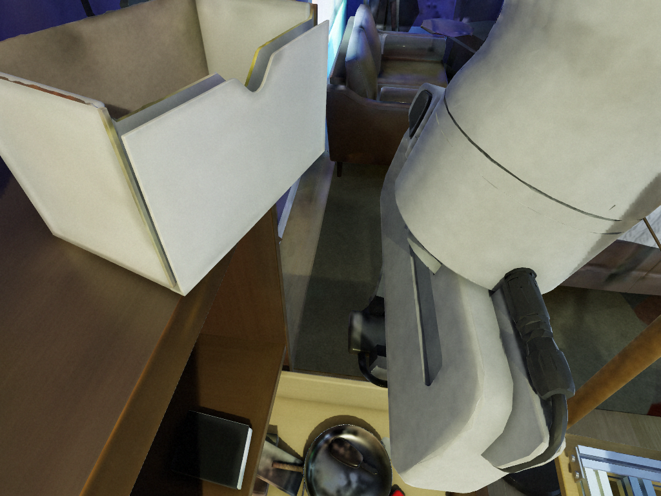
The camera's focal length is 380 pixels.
The difference in camera distance, the car key at pixel <338, 449> minus the point at <652, 32>, is 0.488 m.
Between the point at <177, 414> and the open box at pixel <131, 175>, the one that lies farther from the camera is the point at <177, 414>.
The range from the camera to the point at <131, 127> is 0.124 m.
